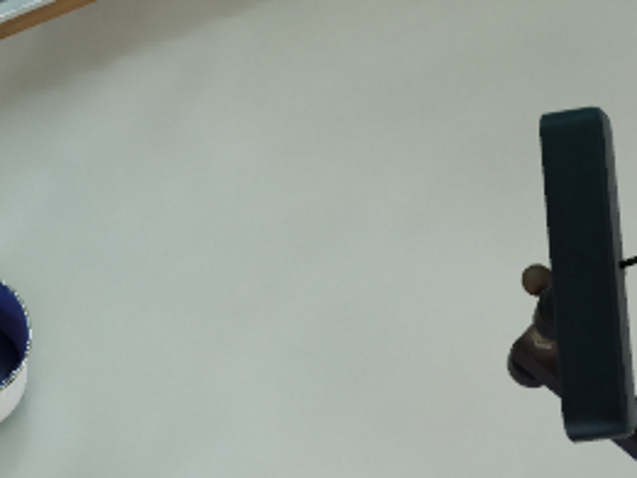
In this image, the depth of pixel [535, 457] is roughly 1.97 metres.
In camera coordinates, pixel [486, 467] has a depth of 1.96 metres.
The distance from pixel [530, 396] to pixel [606, 349] is 0.57 metres.
The estimated depth of pixel [301, 379] from the camera is 1.98 metres.
